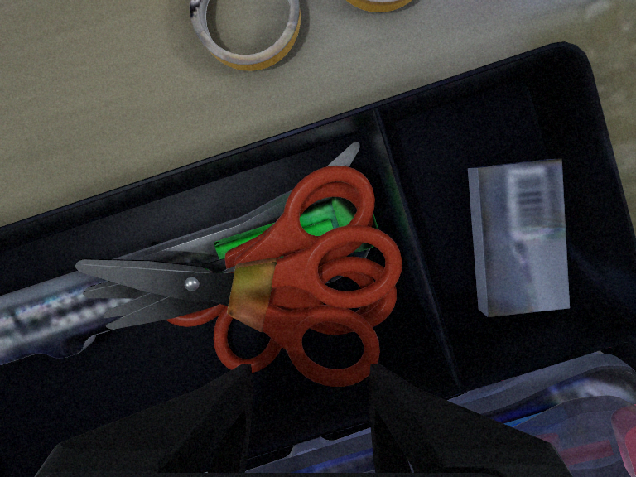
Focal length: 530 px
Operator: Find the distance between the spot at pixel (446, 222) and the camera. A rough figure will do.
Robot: Roughly 7 inches from the viewpoint.
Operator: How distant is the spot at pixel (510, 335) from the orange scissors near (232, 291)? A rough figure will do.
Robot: Around 4 inches, point to point.
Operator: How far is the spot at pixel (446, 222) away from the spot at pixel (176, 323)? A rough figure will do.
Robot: It comes to 4 inches.
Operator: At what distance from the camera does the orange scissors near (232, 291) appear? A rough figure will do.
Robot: I'd say 6 inches.
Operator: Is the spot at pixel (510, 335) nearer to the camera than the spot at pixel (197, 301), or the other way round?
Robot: The spot at pixel (197, 301) is in front.
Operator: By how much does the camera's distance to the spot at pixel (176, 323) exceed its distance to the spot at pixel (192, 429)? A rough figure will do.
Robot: The gap is 4 inches.
